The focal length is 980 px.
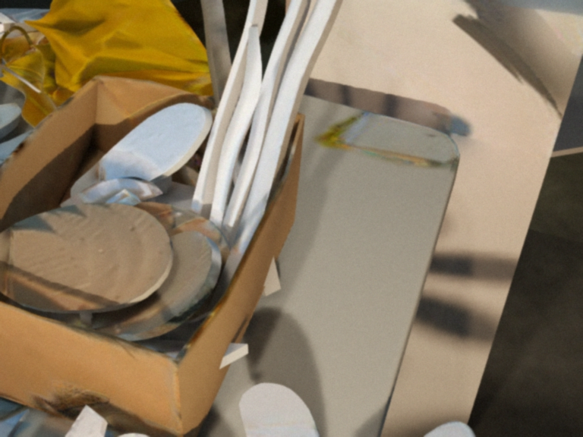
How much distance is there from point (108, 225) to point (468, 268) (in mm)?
771

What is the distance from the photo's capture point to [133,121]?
38.60 inches

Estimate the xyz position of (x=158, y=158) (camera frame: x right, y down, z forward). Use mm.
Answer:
(-123, -56, 904)

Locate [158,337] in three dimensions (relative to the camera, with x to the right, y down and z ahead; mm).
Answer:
(-114, 102, 834)

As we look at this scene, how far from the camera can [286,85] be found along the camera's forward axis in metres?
0.89

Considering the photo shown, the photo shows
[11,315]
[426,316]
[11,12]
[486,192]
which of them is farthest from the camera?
[426,316]

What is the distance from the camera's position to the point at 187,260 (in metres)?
0.81

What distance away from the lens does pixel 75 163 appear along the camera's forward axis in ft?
3.30

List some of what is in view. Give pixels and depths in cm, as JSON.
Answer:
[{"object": "foam stem", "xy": [250, 77], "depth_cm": 90.1}, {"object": "oval discs", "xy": [115, 250], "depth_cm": 79.7}]

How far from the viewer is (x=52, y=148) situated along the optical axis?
3.052 feet

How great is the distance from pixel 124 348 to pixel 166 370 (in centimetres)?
3.5

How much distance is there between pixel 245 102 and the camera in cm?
90.0

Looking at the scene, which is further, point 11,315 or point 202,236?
point 202,236

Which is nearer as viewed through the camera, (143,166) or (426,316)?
(143,166)

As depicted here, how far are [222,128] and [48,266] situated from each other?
0.21m

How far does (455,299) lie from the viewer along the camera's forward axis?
1.50m

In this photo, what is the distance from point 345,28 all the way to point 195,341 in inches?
23.83

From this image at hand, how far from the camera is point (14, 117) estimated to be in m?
1.09
